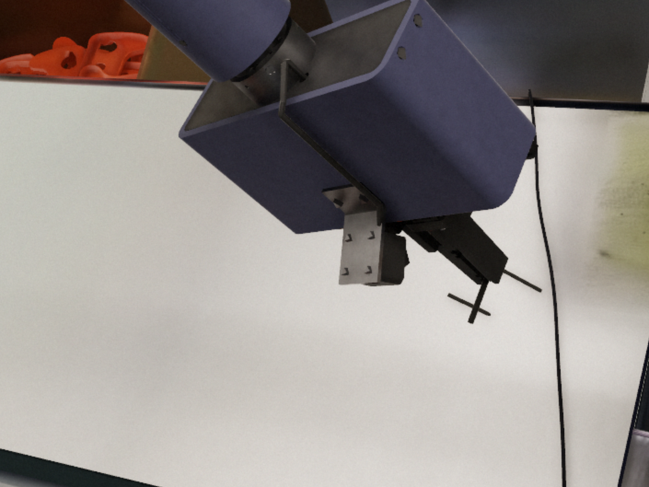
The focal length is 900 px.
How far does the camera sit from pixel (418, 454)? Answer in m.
0.601 meters
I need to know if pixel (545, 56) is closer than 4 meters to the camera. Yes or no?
Yes
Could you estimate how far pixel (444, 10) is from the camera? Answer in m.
1.914 meters
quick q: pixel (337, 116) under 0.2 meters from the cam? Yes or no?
No
